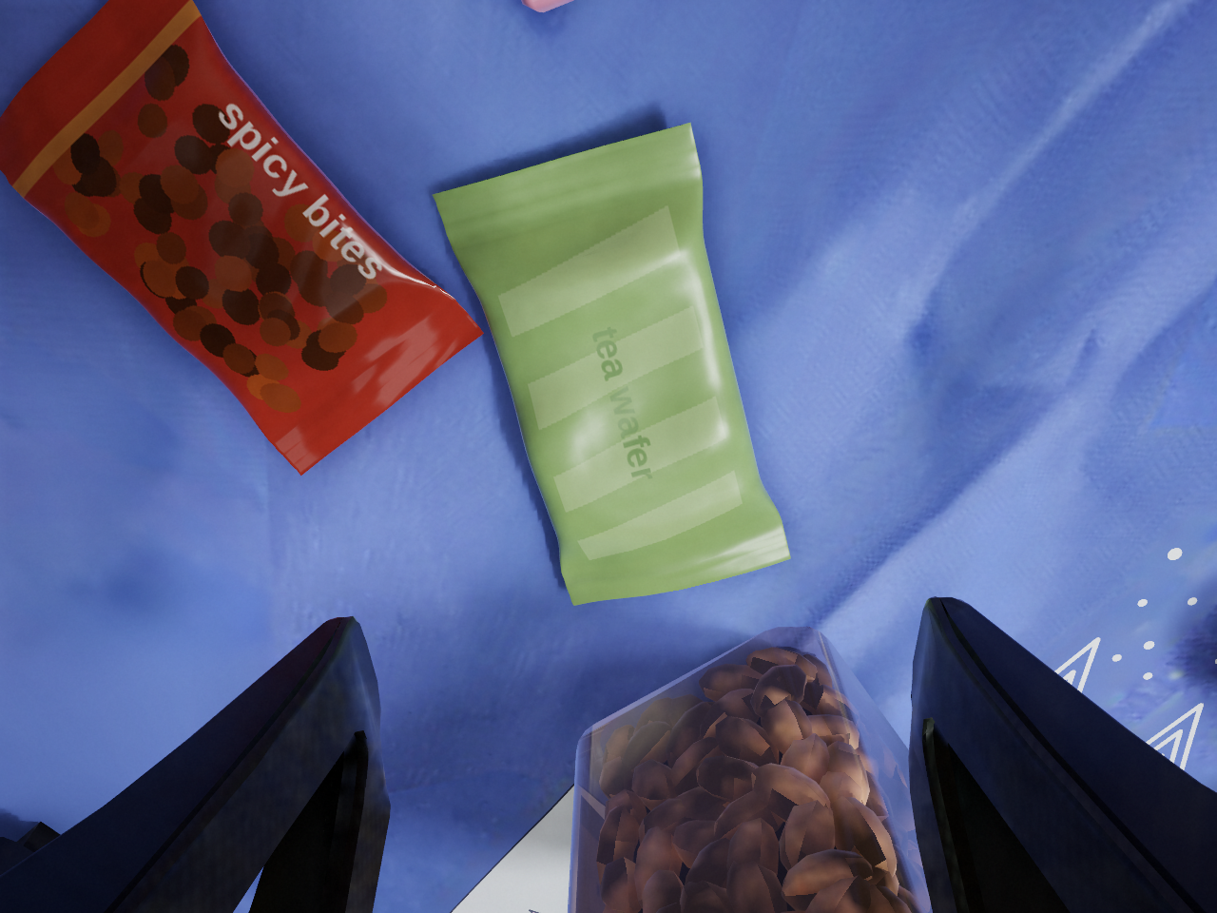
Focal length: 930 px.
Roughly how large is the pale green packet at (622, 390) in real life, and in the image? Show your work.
Actual span ≈ 10.1 cm
Edges: (561, 158), (676, 590)
Span in pixels = √((676 − 561)² + (590 − 158)²) = 447 px
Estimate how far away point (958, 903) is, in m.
0.085
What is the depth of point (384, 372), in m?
0.204
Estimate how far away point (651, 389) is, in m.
0.198
